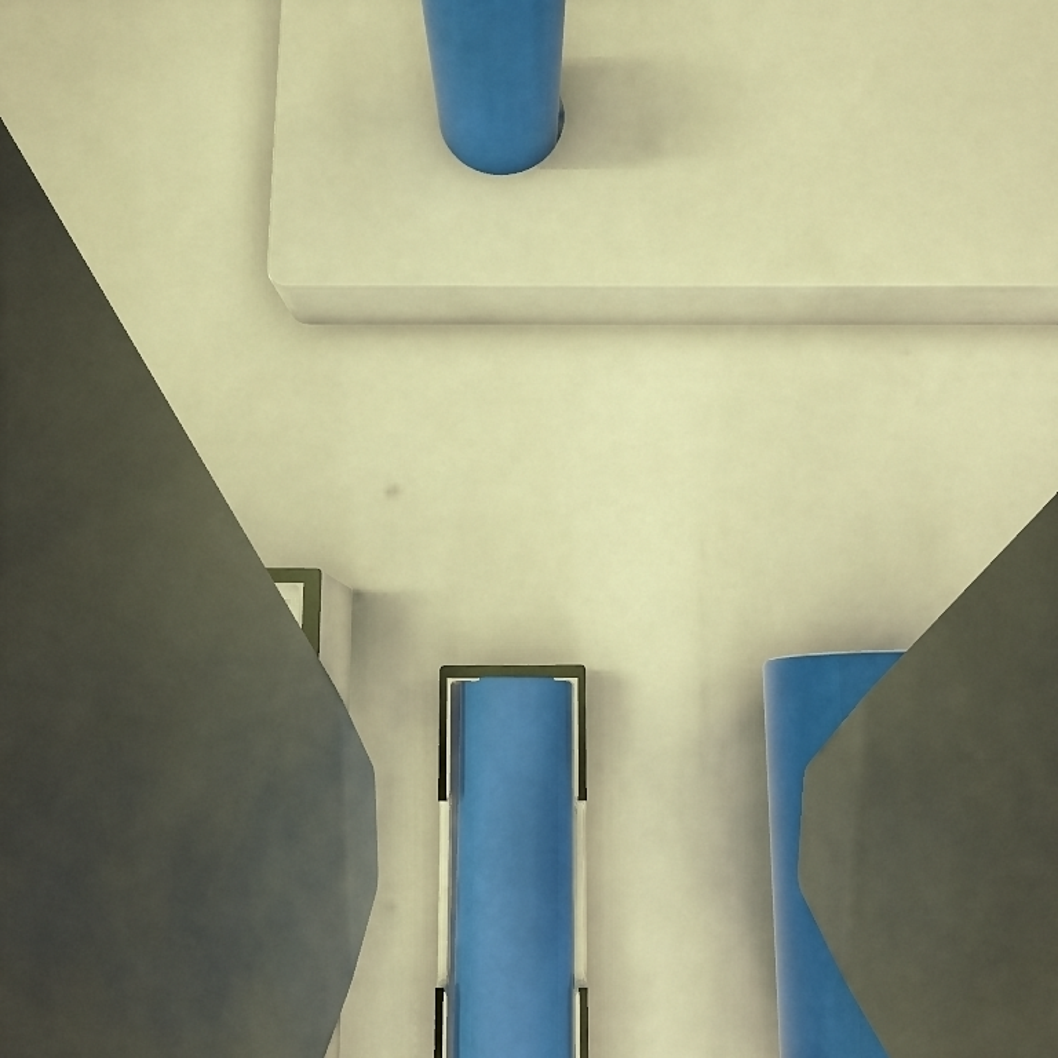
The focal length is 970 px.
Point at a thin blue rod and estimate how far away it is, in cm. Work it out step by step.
Location: (504, 999)
Opposite edges: (457, 867), (572, 867)
Span in pixels = 572 - 457 = 115 px
Actual span ≈ 1.4 cm
Distance = focal length · actual span / span in pixels = 970 · 1.4 / 115 = 11.8 cm
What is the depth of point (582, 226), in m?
0.130
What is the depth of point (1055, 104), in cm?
13.3
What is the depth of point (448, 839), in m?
0.119
